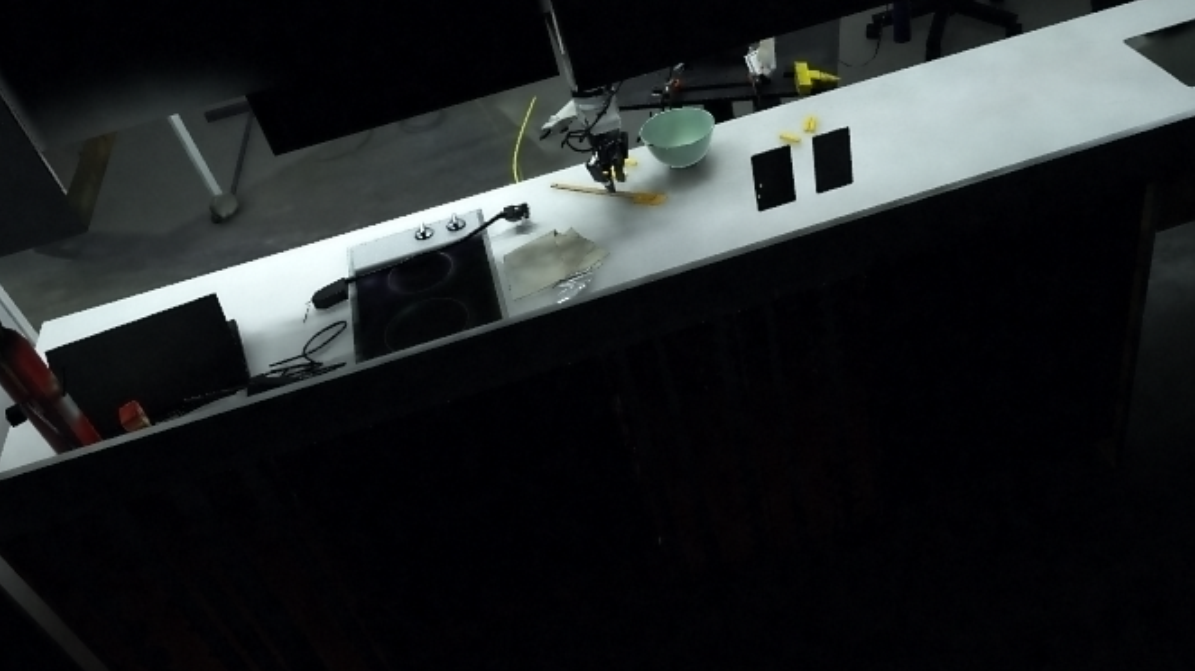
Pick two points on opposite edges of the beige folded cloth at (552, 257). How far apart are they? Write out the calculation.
Actual span: about 19.4 cm
Opposite edges: (505, 276), (593, 242)
Apparent span = sqrt((593 - 505)^2 + (276 - 242)^2) = 94 px
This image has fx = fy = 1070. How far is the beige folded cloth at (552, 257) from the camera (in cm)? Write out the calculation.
Distance = focal length * actual span / apparent span = 1070 * 19.4 / 94 = 220.8 cm
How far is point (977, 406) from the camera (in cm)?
240.9
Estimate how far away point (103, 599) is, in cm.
205.5
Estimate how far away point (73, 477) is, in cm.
186.0
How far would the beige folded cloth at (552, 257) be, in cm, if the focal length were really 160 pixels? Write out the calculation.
Distance = focal length * actual span / apparent span = 160 * 19.4 / 94 = 33.0 cm
